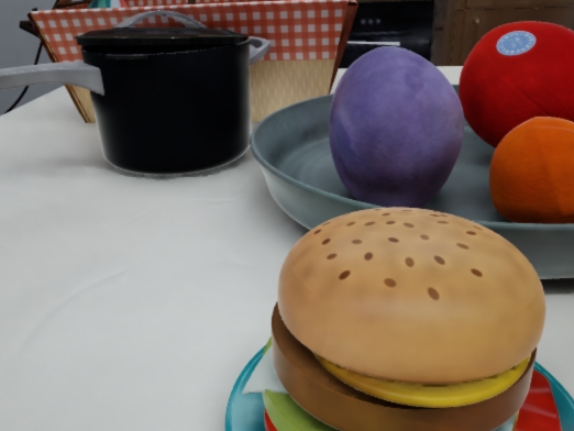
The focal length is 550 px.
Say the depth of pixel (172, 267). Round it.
Approximately 26 centimetres.
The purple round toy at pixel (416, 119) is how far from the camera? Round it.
Roughly 25 centimetres.
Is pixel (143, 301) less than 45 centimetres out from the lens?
Yes
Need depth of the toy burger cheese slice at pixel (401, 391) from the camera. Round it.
About 11 centimetres from the camera.
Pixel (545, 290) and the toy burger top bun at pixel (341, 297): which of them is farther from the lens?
It would be pixel (545, 290).
